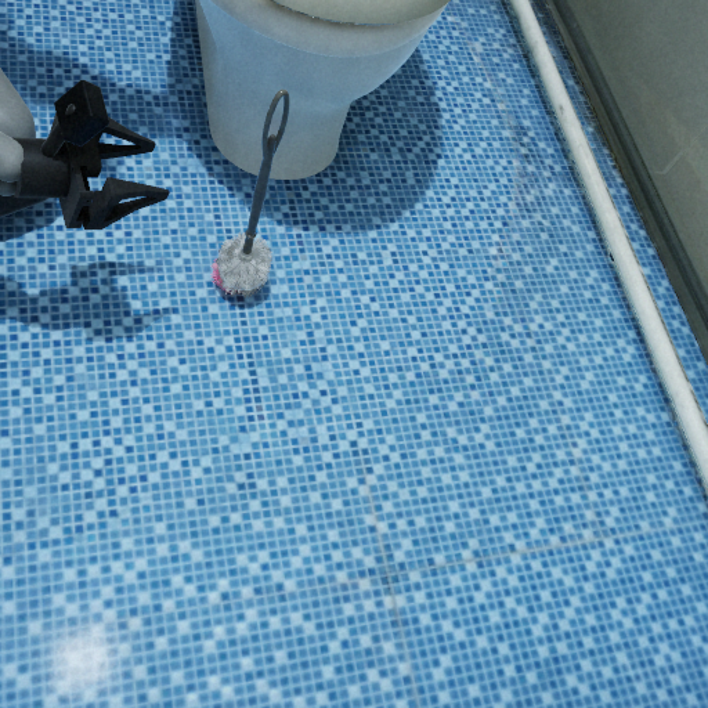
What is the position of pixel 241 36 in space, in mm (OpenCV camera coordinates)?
(-126, -355, 908)

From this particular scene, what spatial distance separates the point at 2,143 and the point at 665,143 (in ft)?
3.54

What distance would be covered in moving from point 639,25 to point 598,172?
1.041 feet

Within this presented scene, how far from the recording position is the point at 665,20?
1.36m

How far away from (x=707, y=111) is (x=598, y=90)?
24.6 cm

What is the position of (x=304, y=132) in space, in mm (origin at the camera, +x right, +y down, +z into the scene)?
(-68, -308, 1126)

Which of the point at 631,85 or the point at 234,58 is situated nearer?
the point at 234,58

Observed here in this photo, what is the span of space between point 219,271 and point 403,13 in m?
0.39

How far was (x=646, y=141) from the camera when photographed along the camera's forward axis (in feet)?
4.66

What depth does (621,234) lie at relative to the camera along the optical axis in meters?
1.26

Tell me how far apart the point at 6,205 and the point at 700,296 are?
101.9cm

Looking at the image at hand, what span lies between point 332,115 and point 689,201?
2.059 feet

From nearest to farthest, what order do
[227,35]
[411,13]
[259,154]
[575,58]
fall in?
[411,13]
[227,35]
[259,154]
[575,58]

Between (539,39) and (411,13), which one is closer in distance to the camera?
(411,13)

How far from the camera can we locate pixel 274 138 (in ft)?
2.77

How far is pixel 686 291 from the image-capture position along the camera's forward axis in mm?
1295

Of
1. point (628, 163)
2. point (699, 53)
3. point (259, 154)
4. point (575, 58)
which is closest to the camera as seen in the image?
point (259, 154)

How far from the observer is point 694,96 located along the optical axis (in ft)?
4.29

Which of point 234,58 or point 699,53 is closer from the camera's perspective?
point 234,58

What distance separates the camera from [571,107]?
1375mm

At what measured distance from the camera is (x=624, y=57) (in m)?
1.47

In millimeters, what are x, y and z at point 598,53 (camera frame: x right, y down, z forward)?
(453, -559, 1507)

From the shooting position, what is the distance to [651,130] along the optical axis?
1409mm
